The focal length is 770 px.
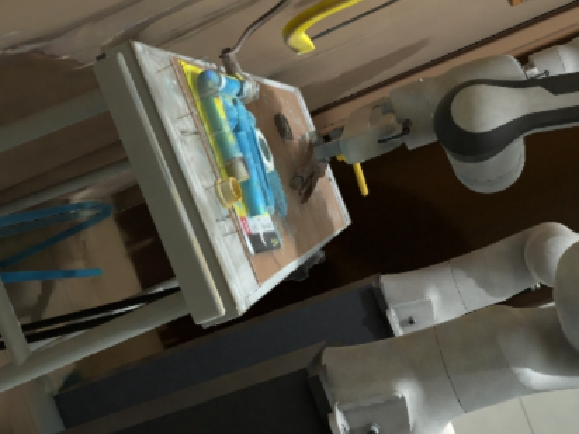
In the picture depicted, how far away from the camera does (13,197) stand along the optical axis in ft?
5.716

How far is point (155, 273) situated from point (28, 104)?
4.004 feet

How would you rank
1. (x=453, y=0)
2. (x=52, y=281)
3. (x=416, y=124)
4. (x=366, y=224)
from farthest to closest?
1. (x=366, y=224)
2. (x=52, y=281)
3. (x=453, y=0)
4. (x=416, y=124)

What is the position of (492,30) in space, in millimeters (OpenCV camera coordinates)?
(507, -467, 1909)

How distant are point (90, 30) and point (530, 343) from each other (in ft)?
1.951

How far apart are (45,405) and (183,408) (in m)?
0.823

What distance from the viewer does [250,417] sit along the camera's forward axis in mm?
912

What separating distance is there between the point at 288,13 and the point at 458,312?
27.70 inches

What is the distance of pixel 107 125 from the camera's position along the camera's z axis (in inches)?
53.66

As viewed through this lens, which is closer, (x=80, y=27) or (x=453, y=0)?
(x=80, y=27)

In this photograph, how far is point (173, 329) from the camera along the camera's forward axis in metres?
2.235

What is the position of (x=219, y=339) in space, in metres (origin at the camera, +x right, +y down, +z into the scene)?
(-0.142, 0.250, 1.574)

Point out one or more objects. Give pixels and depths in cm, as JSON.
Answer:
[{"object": "metal ball valve", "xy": [248, 83], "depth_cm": 96.9}, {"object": "dark locking pliers", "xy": [304, 172], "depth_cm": 116.4}, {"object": "yellow hacksaw", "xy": [293, 27], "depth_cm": 82.4}, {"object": "yellow package card", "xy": [204, 122], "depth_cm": 78.9}]

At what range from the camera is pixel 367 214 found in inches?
82.08

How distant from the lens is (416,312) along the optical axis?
1.482 metres

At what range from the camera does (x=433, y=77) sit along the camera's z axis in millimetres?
1032

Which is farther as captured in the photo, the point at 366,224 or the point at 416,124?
the point at 366,224

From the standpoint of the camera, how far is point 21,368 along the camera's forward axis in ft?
2.838
